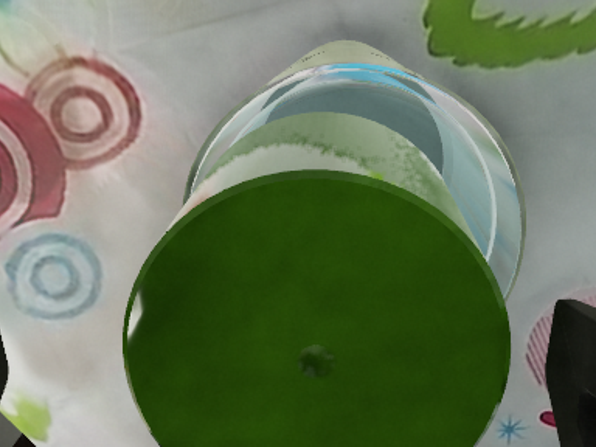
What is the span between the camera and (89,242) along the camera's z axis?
0.219m

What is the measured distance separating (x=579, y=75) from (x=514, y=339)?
3.19 inches

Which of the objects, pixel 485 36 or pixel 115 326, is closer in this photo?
pixel 485 36

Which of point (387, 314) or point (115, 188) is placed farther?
point (115, 188)

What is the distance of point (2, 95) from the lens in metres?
0.207

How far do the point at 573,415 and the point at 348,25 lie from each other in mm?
129

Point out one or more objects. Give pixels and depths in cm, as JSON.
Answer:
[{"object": "green cup", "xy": [278, 239], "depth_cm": 9.0}]

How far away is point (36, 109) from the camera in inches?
8.18

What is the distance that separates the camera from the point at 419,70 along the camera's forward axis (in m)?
0.198

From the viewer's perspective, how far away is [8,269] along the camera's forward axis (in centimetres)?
22.3

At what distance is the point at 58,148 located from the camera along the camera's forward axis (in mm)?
211

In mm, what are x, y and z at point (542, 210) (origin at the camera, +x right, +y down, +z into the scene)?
(71, -4, 207)

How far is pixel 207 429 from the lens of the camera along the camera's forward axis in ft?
0.325

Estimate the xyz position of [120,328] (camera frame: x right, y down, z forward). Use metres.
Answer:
(-0.055, 0.032, 0.227)

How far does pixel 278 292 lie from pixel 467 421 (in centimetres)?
3.1

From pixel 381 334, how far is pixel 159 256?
3.0cm

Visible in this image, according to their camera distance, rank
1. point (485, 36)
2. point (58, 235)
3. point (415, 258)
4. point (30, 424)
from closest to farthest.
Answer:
point (415, 258)
point (485, 36)
point (58, 235)
point (30, 424)

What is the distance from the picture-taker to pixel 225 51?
20.0 centimetres
